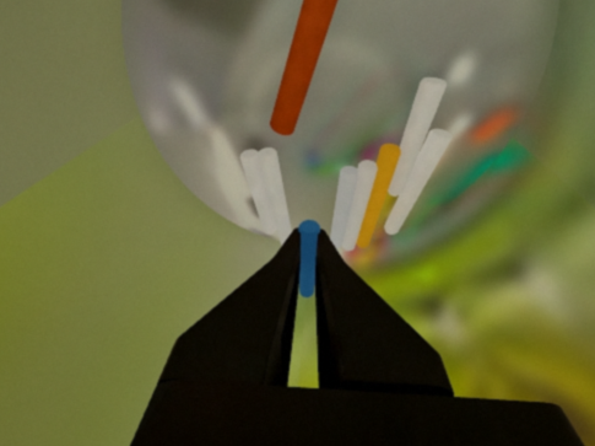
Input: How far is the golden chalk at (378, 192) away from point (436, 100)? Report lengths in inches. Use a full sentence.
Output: The distance from the golden chalk at (378, 192) to point (436, 100) is 1.8 inches.
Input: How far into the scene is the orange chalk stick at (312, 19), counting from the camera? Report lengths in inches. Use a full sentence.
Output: The orange chalk stick at (312, 19) lies at roughly 3.2 inches from the camera.
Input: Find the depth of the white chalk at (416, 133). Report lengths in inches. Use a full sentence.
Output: The white chalk at (416, 133) lies at roughly 4.2 inches from the camera.
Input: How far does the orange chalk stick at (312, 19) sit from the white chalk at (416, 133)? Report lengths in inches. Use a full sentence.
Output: As the crow flies, the white chalk at (416, 133) to the orange chalk stick at (312, 19) is 2.3 inches.
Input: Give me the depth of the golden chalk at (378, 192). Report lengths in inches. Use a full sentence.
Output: The distance from the camera to the golden chalk at (378, 192) is 5.1 inches.
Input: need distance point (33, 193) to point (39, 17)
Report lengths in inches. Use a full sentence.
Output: The Euclidean distance from point (33, 193) to point (39, 17) measures 1.9 inches.
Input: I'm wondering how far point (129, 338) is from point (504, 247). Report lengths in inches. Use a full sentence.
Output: The estimated distance from point (129, 338) to point (504, 247) is 6.2 inches.
